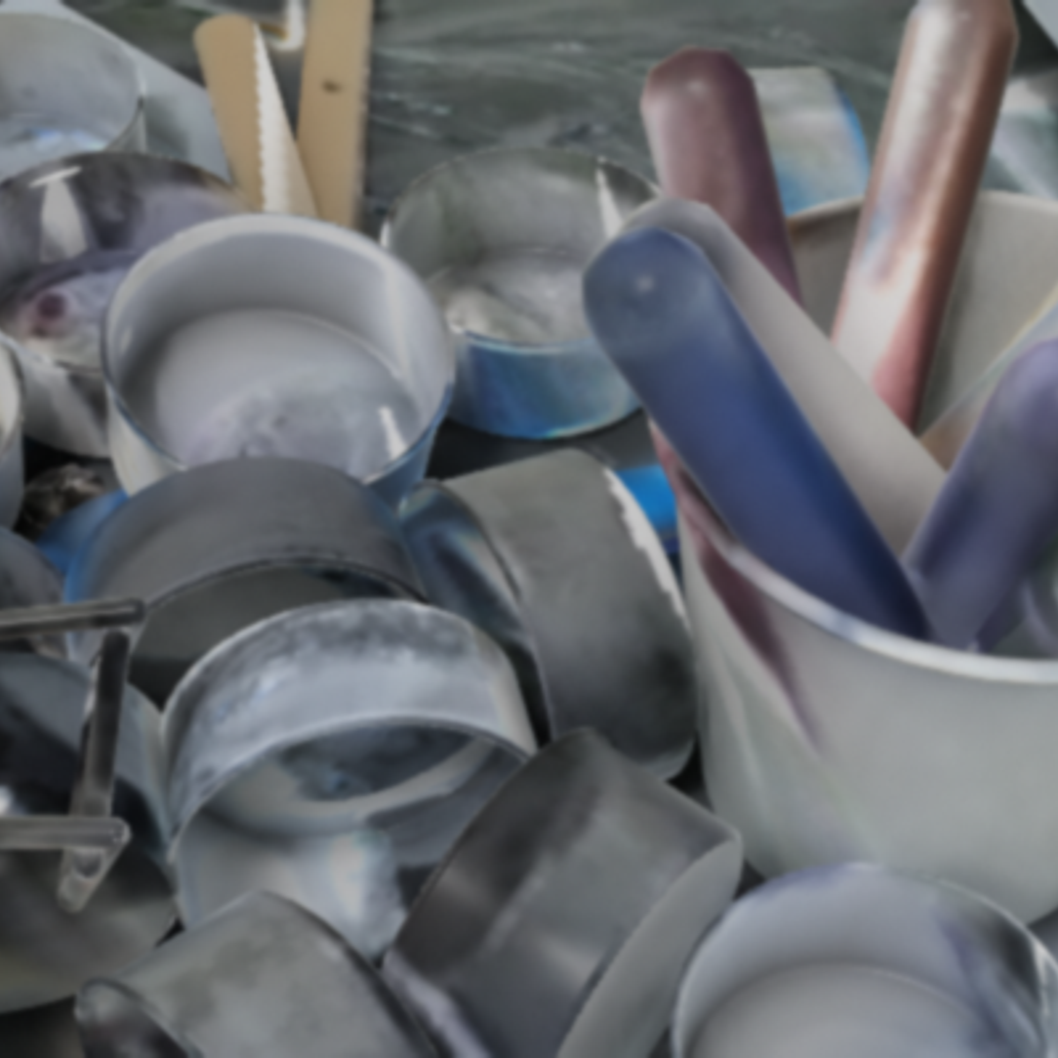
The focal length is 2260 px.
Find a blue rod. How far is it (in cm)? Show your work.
Location: (773, 474)
Edge pixels: (701, 491), (811, 421)
Apparent span = √((811 − 701)² + (491 − 421)²) = 130 px
Actual span ≈ 1.2 cm
Distance = focal length × actual span / apparent span = 2260 × 1.2 / 130 = 20.9 cm
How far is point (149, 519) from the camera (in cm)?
24.3
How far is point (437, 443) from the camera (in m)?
0.306
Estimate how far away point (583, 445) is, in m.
0.307
